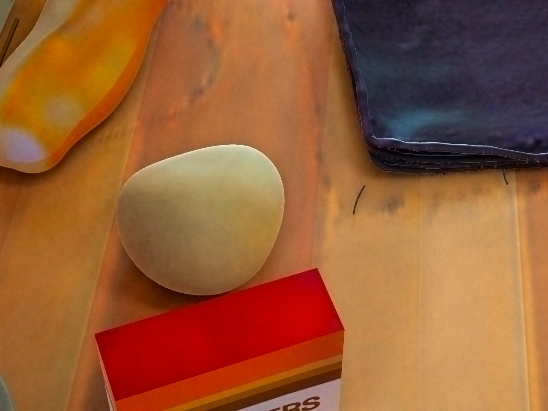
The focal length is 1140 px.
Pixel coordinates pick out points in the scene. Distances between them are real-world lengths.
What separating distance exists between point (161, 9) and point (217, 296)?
115 millimetres

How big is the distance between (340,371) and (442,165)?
4.84 inches

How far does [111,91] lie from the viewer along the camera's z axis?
35.3 cm

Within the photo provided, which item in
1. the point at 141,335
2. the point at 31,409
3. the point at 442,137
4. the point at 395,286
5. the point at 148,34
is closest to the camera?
the point at 141,335

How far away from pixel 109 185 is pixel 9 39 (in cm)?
7.7

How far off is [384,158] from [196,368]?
140 millimetres

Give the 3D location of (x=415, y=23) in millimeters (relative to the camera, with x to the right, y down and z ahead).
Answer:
(48, -62, 385)

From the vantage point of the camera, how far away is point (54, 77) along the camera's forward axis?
33.8 cm

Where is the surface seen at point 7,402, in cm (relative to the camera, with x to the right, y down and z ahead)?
(-4.7, 3.5, 20.2)

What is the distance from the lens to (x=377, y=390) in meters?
0.30

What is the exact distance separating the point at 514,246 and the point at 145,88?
0.428 ft

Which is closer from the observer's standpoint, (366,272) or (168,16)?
(366,272)

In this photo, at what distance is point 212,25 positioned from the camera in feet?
1.29

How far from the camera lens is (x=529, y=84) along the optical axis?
365 millimetres

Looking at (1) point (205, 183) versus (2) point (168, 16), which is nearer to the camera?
(1) point (205, 183)

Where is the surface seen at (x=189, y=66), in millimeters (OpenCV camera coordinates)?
(-28, -47, 381)

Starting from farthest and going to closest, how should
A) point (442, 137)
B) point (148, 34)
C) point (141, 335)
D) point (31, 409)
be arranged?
1. point (148, 34)
2. point (442, 137)
3. point (31, 409)
4. point (141, 335)

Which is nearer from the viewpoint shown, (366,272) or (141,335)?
(141,335)

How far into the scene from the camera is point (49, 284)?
321 millimetres

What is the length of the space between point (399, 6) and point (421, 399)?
0.493ft

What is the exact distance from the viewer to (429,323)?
31.3cm

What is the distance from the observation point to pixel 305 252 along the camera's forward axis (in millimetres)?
329

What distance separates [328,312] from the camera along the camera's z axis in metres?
0.23
